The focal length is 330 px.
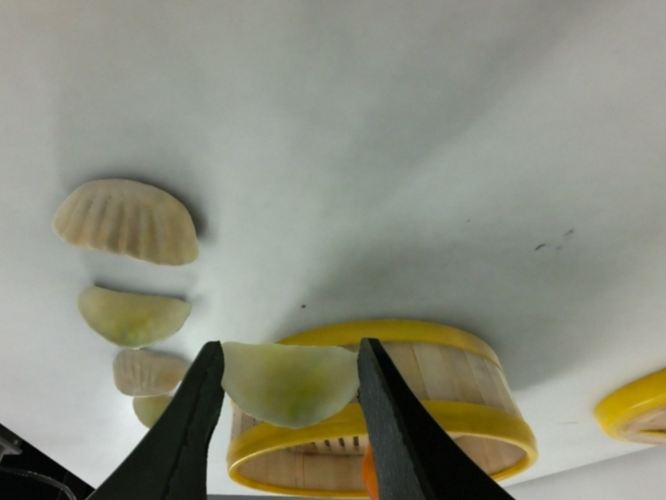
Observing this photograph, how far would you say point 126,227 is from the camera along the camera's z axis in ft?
0.370

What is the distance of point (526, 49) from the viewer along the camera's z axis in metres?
0.117

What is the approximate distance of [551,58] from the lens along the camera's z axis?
0.394ft

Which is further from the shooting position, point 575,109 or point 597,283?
point 597,283

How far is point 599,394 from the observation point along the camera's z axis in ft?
1.084

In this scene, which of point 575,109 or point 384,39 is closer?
point 384,39

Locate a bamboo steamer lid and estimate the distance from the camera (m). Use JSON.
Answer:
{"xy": [653, 418], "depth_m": 0.316}

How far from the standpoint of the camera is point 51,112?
0.343 ft

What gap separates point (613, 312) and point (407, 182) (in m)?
0.176

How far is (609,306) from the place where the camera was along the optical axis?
22.5cm

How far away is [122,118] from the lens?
0.110 meters

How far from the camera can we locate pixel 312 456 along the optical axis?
32.7 centimetres

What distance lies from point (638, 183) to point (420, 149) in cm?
9.4

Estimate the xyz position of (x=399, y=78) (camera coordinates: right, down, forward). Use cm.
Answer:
(1.9, -5.3, 11.6)

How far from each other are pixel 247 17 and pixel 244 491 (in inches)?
30.77

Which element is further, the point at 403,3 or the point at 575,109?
the point at 575,109

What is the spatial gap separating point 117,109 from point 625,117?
174 mm

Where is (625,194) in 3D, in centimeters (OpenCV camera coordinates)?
(11.8, -2.1, 16.3)
